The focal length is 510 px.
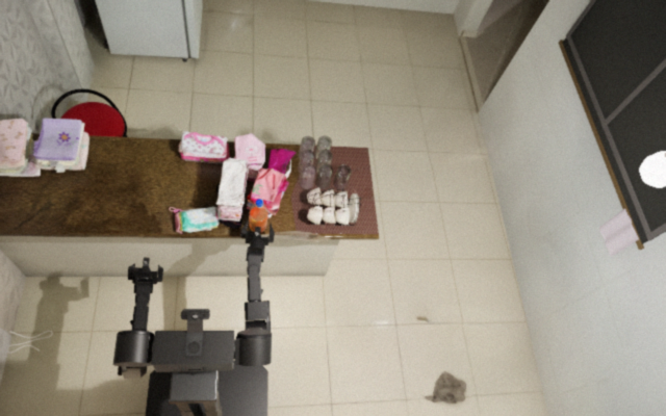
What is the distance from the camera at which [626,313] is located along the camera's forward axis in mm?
2511

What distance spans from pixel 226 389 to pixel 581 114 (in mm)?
2486

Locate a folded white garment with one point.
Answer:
(235, 189)

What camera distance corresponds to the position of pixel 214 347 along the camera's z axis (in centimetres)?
170.0

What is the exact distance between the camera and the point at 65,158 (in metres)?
2.262

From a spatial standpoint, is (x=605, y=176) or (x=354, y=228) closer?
(x=354, y=228)

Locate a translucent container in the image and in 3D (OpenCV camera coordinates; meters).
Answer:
[306, 182], at (-0.129, -0.124, 2.469)

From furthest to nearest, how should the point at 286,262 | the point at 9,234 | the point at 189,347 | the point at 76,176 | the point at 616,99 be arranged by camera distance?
the point at 286,262, the point at 616,99, the point at 76,176, the point at 9,234, the point at 189,347

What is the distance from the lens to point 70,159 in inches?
89.59

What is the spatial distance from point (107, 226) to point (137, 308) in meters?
0.421

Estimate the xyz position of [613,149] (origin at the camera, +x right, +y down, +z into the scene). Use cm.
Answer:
(144.4, -30.3, 262.4)

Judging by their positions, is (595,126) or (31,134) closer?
(31,134)

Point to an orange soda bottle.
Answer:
(260, 217)

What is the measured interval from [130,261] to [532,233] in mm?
2520

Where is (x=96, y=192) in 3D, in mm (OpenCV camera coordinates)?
(-1080, -69, 2326)

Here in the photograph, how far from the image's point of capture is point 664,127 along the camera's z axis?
2.314 metres

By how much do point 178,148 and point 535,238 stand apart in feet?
7.533

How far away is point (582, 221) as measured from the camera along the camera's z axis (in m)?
2.876

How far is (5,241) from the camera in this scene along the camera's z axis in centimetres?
258.9

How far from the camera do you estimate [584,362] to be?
2.808 m
